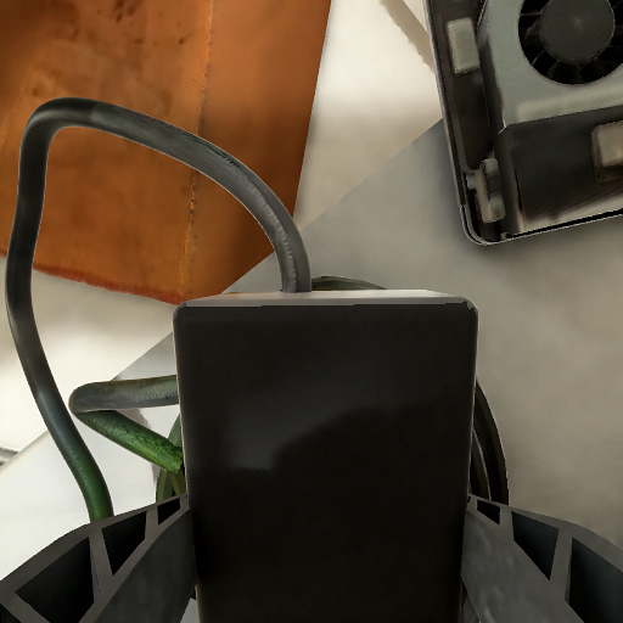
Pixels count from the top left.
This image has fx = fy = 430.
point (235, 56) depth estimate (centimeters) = 25
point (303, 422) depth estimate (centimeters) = 8
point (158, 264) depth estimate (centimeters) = 26
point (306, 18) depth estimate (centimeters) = 25
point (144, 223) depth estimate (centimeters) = 26
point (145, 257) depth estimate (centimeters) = 26
